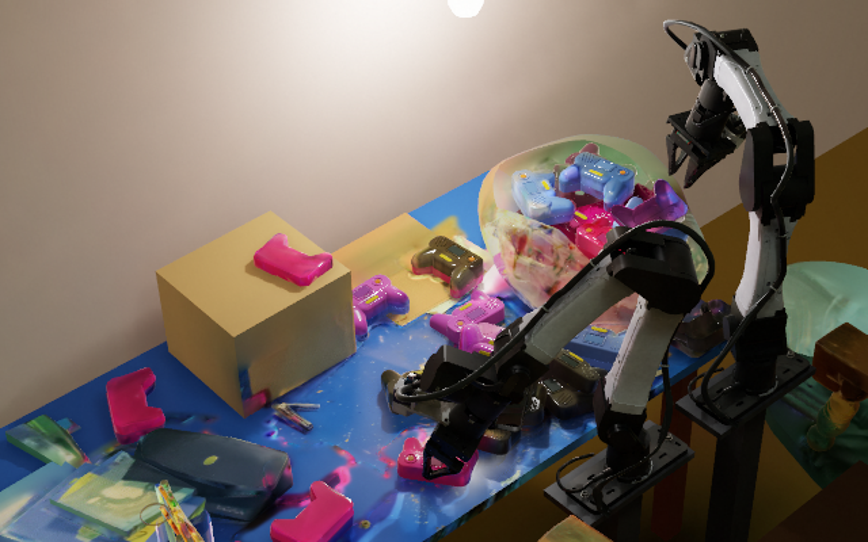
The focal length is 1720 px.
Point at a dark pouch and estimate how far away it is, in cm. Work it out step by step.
Pixel: (231, 495)
Edge pixels: (154, 467), (291, 487)
Span in pixels = √((291 − 154)² + (487 − 467)²) = 138 px
Real span ≈ 20.4 cm
Depth = focal length × real span ÷ span in pixels = 1720 × 20.4 ÷ 138 = 254.3 cm
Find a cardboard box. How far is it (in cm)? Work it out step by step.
Pixel: (225, 296)
Edge pixels: (215, 238), (302, 383)
Span in pixels = √((302 − 215)² + (383 − 238)²) = 169 px
Real span ≈ 26.8 cm
Depth = focal length × real span ÷ span in pixels = 1720 × 26.8 ÷ 169 = 272.8 cm
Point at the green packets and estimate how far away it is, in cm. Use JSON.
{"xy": [34, 441], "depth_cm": 260.3}
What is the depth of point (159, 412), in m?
2.597
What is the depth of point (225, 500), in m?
2.504
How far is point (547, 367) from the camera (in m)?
2.364
